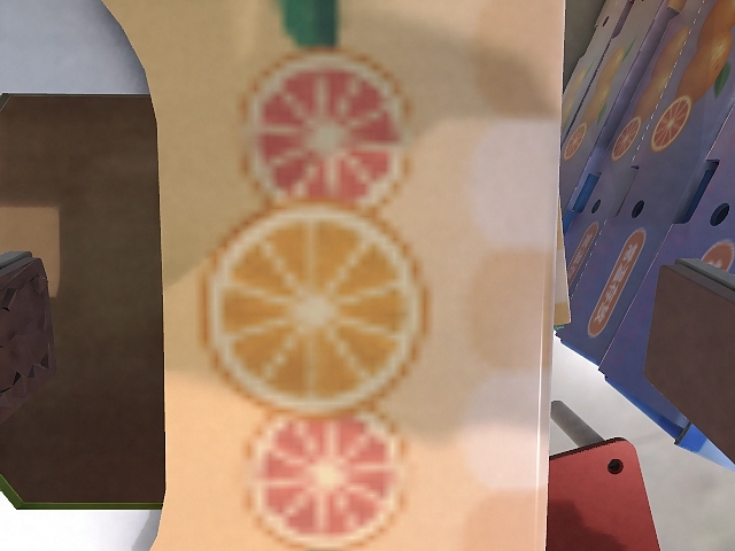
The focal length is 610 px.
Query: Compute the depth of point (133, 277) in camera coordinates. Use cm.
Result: 19.0
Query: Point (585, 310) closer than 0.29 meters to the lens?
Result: no
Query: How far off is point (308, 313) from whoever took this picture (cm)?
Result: 10.0
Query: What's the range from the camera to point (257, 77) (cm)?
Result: 9.6
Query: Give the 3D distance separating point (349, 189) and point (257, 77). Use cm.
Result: 2.3
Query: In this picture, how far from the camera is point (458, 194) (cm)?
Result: 10.0
